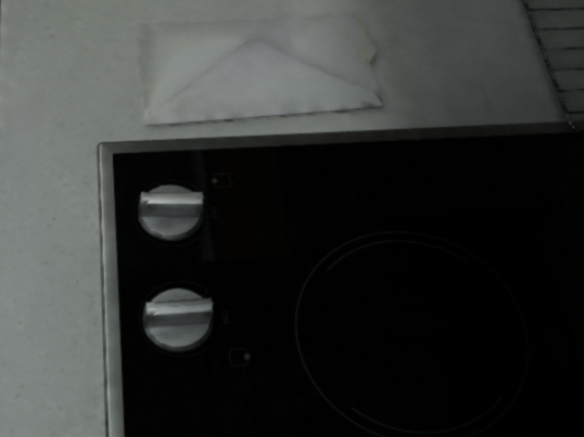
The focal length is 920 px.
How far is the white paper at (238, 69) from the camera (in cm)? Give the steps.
Actual size ≈ 16.5 cm
Endpoints: (142, 75), (370, 62)
Size in pixels = √((370 − 142)² + (75 − 62)²) = 228 px
Distance from the camera = focal length × actual size / size in pixels = 920 × 16.5 / 228 = 66.6 cm
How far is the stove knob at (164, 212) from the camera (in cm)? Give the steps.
Actual size ≈ 4.1 cm
Endpoints: (138, 212), (203, 212)
Size in pixels = 203 − 138 = 65 px
Distance from the camera = focal length × actual size / size in pixels = 920 × 4.1 / 65 = 58.0 cm
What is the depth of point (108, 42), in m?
0.668
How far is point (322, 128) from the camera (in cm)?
63.9
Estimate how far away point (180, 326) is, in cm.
53.9
